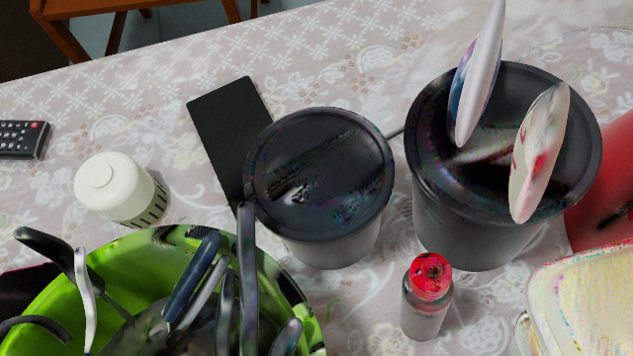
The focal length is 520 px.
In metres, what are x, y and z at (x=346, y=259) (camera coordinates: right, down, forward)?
(0.027, 0.073, 0.460)

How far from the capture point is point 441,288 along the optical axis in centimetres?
31.5

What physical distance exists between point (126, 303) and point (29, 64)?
1268mm

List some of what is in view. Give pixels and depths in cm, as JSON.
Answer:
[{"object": "black utensil", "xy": [45, 247], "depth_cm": 33.7}]

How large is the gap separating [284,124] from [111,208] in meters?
0.19

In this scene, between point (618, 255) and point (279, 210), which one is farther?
point (279, 210)

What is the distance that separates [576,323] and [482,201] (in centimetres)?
9.3

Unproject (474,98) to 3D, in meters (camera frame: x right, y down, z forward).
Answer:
(0.070, -0.035, 0.228)

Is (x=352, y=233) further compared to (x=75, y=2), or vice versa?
(x=75, y=2)

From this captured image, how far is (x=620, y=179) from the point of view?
40.6 cm

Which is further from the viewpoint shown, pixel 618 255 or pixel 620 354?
pixel 618 255

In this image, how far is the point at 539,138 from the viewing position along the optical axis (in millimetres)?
294

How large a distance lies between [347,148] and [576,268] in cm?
18.8

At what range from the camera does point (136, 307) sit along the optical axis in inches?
17.31

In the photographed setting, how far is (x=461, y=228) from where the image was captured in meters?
0.38

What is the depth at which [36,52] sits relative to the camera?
149.6 centimetres

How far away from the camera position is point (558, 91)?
0.31m

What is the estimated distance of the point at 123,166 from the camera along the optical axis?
49.2 centimetres
